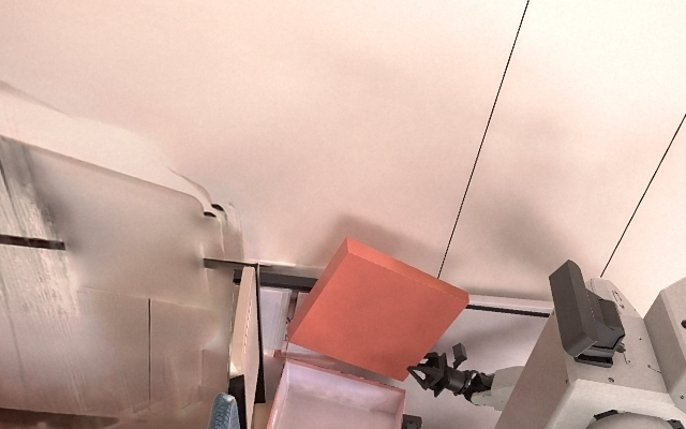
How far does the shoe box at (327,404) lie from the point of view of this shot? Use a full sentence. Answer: Relative to the camera, the shoe box at (327,404) sits at a depth of 1.88 m.
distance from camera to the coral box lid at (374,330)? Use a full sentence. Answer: In this image, the depth of the coral box lid at (374,330) is roughly 1.66 m.
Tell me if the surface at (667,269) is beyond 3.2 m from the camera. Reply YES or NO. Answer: NO.
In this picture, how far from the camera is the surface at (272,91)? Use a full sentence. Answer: The distance between the camera and the surface at (272,91) comes out to 1.47 m.
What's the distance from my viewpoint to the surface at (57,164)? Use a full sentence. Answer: The surface at (57,164) has a depth from the camera of 1.55 m.
